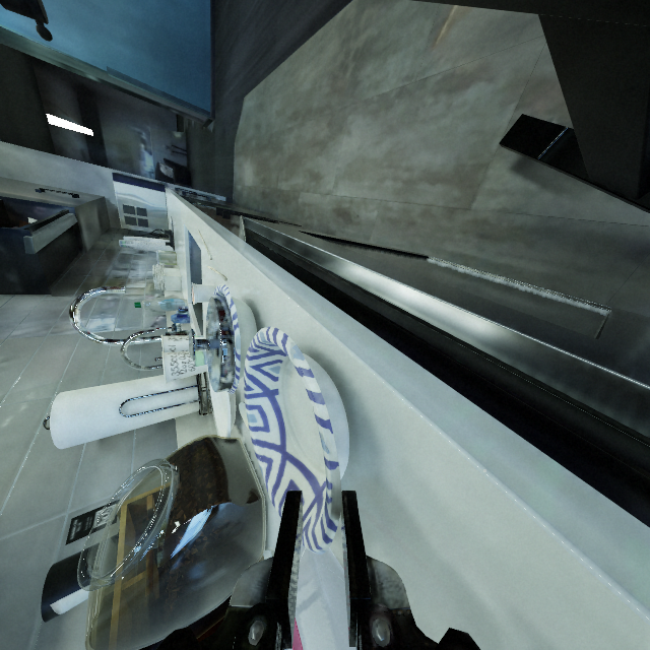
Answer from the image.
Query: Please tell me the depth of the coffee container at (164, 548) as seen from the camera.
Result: The camera is separated from the coffee container at (164, 548) by 242 mm.
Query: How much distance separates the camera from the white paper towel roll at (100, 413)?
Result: The white paper towel roll at (100, 413) has a depth from the camera of 522 mm.
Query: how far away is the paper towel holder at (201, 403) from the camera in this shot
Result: The paper towel holder at (201, 403) is at a depth of 631 mm.
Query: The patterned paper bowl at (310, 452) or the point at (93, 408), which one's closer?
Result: Looking at the point at (93, 408) and the patterned paper bowl at (310, 452), the camera sits closer to the patterned paper bowl at (310, 452).
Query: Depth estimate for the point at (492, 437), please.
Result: The depth of the point at (492, 437) is 101 mm.
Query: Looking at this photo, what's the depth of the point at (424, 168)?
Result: Relative to the camera, the point at (424, 168) sits at a depth of 940 mm.
